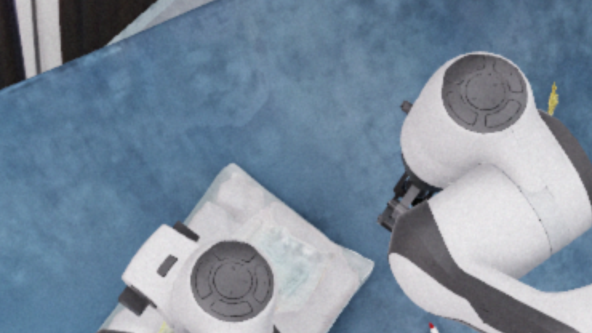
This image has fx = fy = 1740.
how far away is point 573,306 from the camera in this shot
128 centimetres

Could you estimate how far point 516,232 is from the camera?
140 centimetres

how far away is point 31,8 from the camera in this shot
216 centimetres

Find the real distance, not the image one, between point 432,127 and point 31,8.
88 centimetres

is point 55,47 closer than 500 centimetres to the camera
yes

